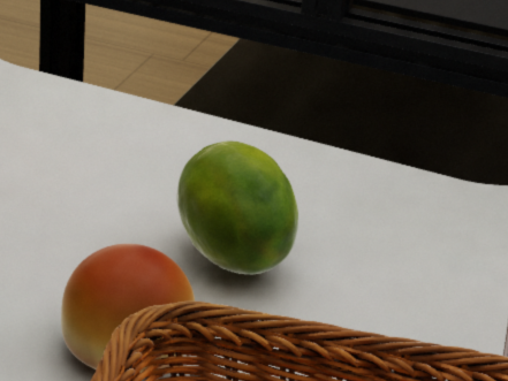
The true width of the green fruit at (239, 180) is 2.5 inches.
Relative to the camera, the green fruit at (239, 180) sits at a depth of 33.8 inches.
